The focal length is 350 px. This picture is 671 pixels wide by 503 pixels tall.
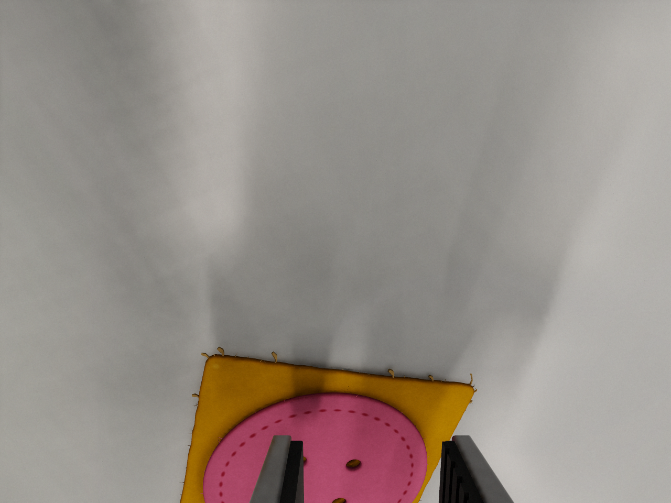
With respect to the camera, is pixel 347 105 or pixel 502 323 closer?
pixel 347 105

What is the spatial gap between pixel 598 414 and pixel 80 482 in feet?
0.638

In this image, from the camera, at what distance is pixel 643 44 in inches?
3.60

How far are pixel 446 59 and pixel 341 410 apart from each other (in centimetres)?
10.7

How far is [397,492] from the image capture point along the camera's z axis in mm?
136

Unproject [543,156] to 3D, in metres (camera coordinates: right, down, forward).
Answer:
(0.058, -0.027, 0.099)

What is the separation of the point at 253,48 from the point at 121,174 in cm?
4.4

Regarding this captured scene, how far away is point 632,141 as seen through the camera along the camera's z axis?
0.101m

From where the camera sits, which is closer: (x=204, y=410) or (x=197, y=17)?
(x=197, y=17)

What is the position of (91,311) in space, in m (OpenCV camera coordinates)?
(-0.068, 0.017, 0.098)

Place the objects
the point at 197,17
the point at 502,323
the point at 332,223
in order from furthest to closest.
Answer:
the point at 502,323
the point at 332,223
the point at 197,17

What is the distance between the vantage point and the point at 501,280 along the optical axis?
0.113 meters

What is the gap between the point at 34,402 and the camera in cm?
10.6

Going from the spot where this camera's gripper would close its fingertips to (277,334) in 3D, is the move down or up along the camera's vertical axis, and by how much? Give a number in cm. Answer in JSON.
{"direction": "up", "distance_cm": 3.1}

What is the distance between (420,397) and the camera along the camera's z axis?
0.123 metres

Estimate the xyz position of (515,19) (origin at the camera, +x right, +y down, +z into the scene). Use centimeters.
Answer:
(4.3, -5.6, 8.5)

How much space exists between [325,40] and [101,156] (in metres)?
0.059

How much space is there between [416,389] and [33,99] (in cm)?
13.2

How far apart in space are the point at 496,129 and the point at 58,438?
0.161m

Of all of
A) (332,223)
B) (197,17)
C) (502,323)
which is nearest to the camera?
(197,17)

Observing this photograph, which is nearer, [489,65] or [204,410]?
[489,65]

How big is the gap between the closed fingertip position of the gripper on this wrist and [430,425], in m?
0.049

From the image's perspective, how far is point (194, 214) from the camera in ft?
0.301

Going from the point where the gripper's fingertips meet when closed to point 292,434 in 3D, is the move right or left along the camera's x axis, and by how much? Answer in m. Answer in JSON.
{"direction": "left", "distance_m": 0.023}

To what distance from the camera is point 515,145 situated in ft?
0.318

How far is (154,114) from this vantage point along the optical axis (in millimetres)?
82

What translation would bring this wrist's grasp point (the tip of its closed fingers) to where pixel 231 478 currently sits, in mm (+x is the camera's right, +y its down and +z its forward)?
(-45, 22, 33)
